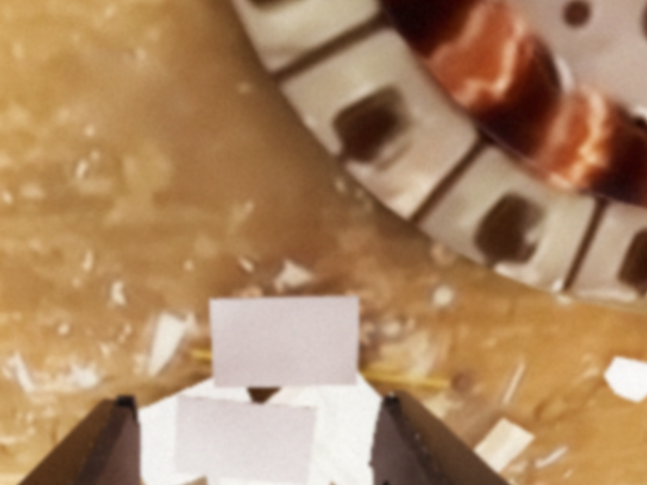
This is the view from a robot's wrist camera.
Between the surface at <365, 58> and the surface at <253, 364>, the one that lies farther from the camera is the surface at <253, 364>.
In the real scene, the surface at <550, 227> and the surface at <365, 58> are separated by 37 millimetres, point to point.
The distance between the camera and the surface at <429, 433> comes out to 81 millimetres.
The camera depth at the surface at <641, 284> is 97 millimetres.
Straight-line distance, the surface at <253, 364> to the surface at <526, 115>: 61 millimetres.
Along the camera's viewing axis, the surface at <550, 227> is 93 millimetres out.
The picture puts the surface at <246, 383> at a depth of 111 millimetres.
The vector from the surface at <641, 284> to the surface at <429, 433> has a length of 44 millimetres.
